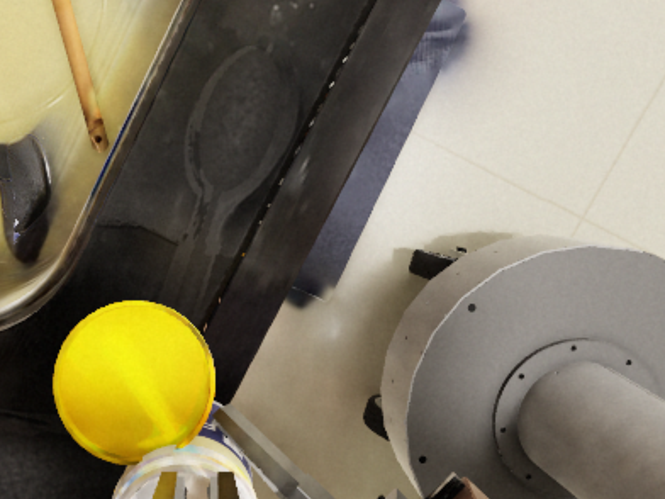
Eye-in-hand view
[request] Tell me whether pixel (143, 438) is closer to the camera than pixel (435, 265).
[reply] yep
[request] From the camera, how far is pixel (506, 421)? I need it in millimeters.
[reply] 1008 mm
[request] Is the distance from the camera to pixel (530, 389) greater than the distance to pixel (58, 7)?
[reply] yep
